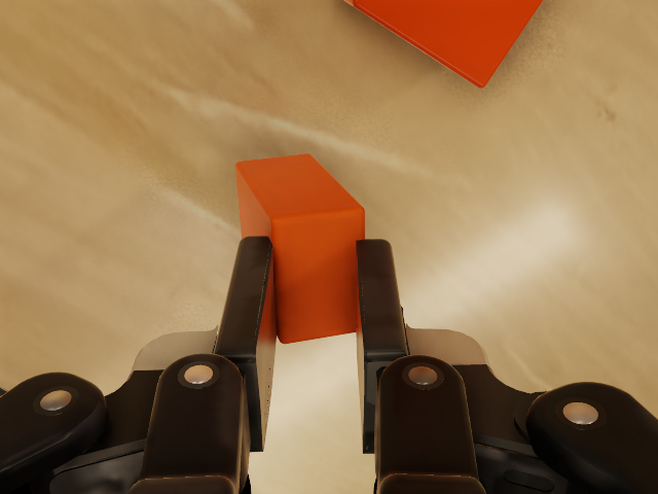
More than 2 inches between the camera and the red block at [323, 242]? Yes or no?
Yes
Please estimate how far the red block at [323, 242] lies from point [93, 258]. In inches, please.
Close to 3.1 inches.
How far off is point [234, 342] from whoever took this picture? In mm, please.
Depth: 113 millimeters.
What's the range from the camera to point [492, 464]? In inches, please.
3.9 inches, roughly.
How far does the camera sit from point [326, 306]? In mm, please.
I'd say 146 millimeters.
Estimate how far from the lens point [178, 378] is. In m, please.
Approximately 0.103 meters.
